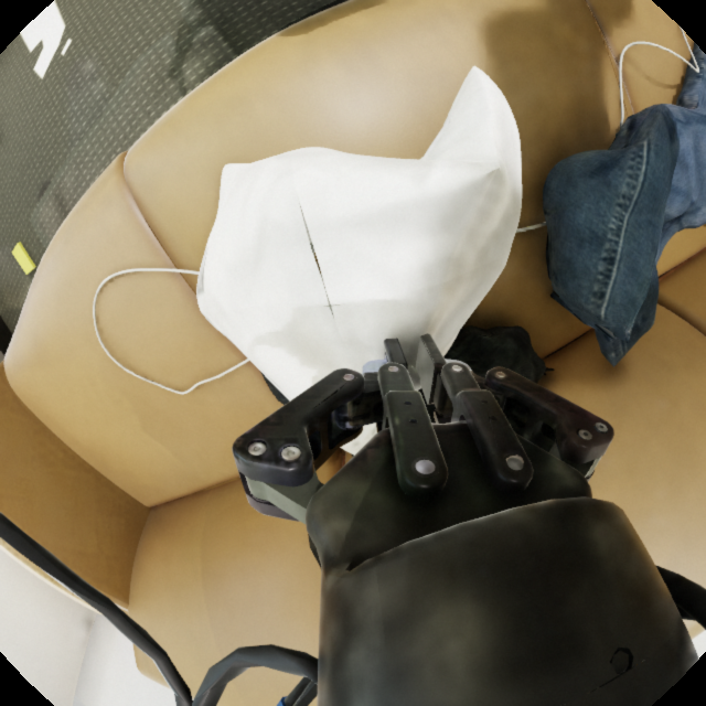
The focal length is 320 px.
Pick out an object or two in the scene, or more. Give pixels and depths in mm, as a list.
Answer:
- blue denim jeans (589, 205): 191 mm
- white cloth (442, 228): 126 mm

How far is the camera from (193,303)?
331 millimetres

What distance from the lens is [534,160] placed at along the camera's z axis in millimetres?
229

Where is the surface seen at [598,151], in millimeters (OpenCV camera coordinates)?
(212, -174, 178)

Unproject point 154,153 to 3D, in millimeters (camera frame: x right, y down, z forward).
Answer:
(-205, -206, 240)

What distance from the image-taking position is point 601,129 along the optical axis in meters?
0.213

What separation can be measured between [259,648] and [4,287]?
63.38 inches

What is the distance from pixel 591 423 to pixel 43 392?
2.562 ft

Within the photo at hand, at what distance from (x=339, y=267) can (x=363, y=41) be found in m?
0.229

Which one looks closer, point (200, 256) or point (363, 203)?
point (363, 203)

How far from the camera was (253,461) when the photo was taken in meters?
0.080

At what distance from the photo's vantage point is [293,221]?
6.12 inches

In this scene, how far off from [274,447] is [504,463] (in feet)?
0.207

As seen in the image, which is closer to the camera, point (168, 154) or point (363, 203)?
point (363, 203)

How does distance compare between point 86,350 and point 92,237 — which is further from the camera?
point 86,350

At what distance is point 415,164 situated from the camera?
0.375 feet

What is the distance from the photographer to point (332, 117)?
0.213 meters

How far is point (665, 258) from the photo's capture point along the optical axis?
32.5 cm
